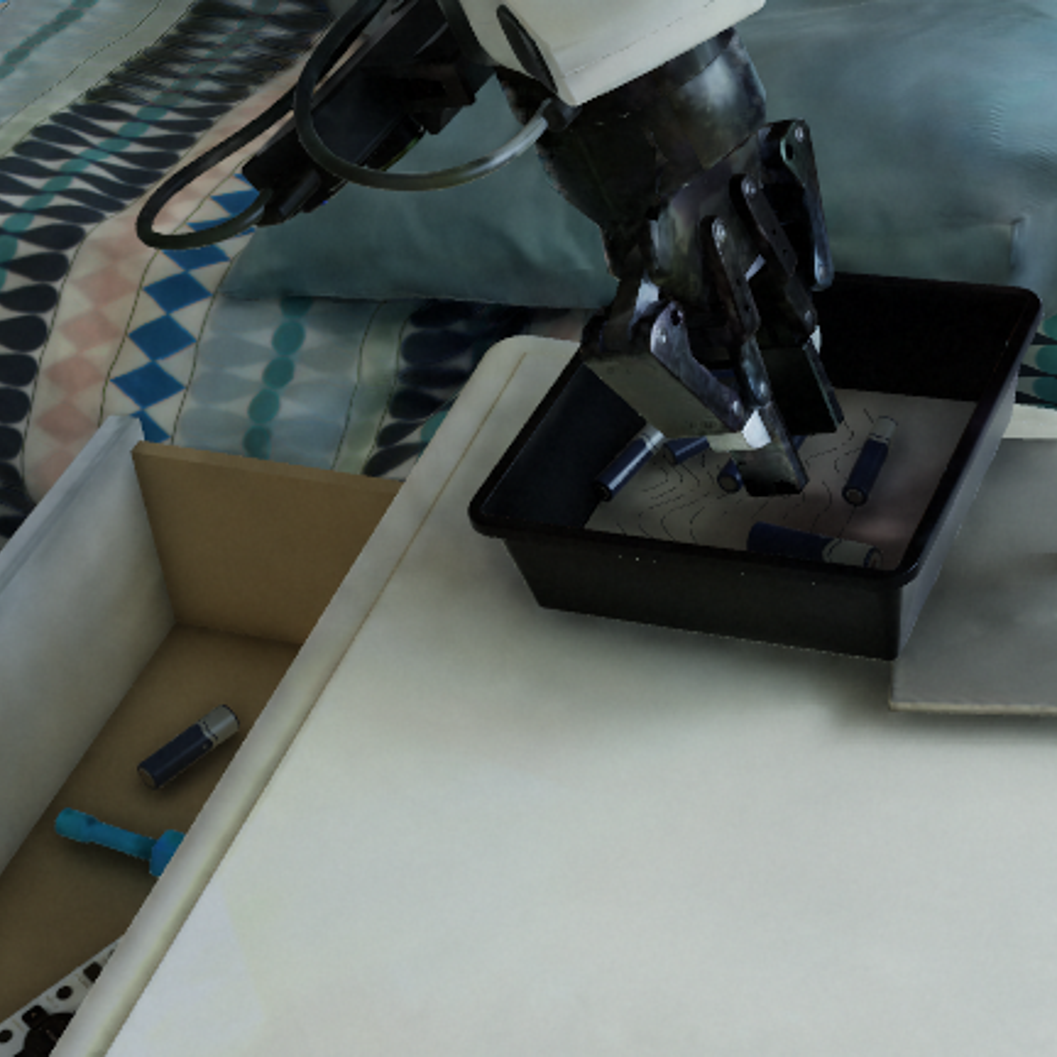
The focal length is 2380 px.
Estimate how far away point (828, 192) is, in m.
0.99
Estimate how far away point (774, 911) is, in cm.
76.7
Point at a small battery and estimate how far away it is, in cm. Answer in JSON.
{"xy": [637, 451], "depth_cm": 92.1}
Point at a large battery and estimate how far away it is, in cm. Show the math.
Pixel: (167, 759)
Edge pixels: (144, 780), (234, 712)
Size in the image = sqrt((234 - 144)^2 + (780 - 712)^2) = 113 px
Physical size ≈ 5.1 cm
Distance = focal length * physical size / size in the image = 2380 * 5.1 / 113 = 107.4 cm
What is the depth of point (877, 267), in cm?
98.3
